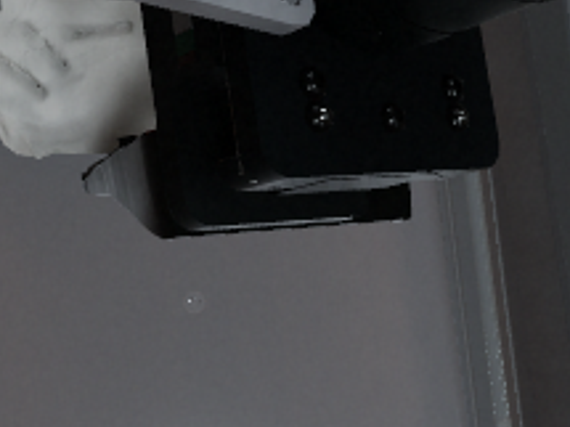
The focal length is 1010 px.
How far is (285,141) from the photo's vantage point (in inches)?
6.66

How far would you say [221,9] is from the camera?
0.518 feet

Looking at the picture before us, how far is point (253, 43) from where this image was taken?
0.168 m

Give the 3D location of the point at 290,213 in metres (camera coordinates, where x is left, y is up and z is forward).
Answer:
(-0.001, 0.000, 0.196)

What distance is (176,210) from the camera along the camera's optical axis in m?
0.183

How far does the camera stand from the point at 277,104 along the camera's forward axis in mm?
169

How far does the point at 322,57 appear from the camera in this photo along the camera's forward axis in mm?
178

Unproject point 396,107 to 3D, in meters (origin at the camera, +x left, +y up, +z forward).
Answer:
(-0.021, 0.020, 0.186)

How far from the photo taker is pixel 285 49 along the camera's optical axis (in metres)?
0.172

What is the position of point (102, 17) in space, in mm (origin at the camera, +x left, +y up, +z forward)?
(50, 53, 279)

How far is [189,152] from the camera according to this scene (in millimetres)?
182

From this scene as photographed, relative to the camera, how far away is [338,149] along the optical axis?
0.177 metres
